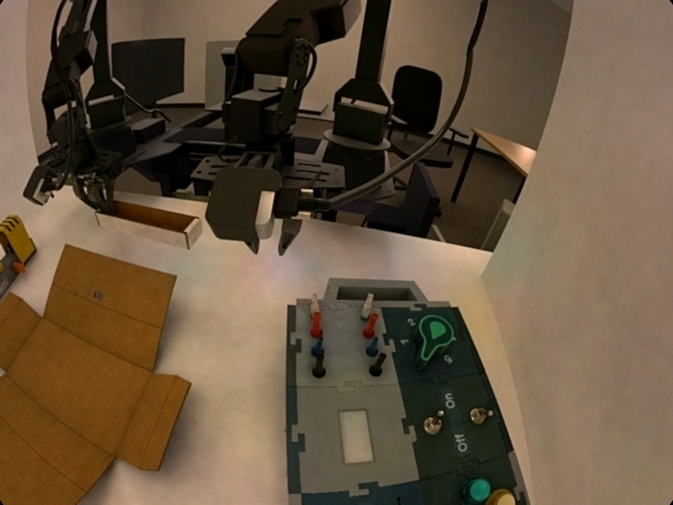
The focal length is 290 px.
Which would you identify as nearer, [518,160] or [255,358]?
[255,358]

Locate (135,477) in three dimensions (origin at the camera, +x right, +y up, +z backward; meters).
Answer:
(-0.215, -0.240, -0.187)

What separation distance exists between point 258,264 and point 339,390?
0.949ft

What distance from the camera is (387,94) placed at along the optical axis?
0.429 meters

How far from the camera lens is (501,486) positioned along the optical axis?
0.565 ft

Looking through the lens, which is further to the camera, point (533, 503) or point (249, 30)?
point (533, 503)

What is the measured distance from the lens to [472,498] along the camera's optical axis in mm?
160

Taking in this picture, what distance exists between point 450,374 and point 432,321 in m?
0.063

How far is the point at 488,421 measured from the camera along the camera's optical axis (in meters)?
0.229

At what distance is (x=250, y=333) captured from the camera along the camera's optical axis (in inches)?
14.56

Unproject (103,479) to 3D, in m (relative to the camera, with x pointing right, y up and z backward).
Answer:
(-0.255, -0.248, -0.169)

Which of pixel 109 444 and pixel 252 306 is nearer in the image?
pixel 109 444

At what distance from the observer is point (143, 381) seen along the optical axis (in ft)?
0.905

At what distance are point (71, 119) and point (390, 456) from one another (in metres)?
0.482

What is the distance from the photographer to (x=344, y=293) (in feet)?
1.192

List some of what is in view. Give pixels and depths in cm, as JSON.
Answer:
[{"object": "tray", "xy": [142, 218], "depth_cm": 39.8}, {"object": "hood", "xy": [20, 237], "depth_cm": 32.4}]

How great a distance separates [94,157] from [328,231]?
17.77 inches

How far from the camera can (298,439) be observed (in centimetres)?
20.9
